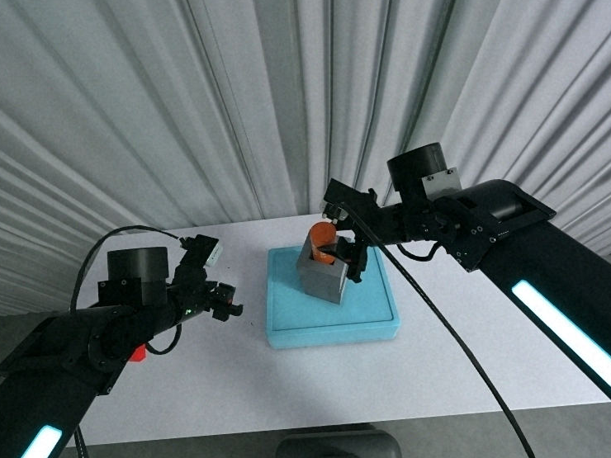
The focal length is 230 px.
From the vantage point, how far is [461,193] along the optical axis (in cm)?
22.3

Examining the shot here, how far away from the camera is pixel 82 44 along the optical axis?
1.385 ft

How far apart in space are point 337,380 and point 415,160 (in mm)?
533

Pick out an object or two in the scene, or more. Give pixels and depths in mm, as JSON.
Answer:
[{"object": "orange cylinder", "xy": [324, 236], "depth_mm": 404}]

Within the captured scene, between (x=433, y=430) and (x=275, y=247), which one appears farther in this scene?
(x=433, y=430)

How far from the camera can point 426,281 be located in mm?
681

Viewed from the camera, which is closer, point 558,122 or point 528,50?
point 528,50

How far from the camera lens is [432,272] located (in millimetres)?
696

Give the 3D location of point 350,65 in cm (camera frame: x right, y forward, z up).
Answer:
(9.3, 47.9, 33.9)

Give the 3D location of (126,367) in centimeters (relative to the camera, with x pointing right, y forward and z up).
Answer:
(-47.3, 61.6, -36.6)

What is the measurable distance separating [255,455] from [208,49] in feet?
4.895

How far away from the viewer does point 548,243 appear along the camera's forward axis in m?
0.181

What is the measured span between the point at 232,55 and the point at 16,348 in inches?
20.43

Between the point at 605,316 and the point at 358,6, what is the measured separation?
1.719 ft

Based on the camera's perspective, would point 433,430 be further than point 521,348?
Yes

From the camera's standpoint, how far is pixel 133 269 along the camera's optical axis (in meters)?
0.274

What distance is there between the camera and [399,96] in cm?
53.6

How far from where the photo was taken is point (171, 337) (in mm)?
650
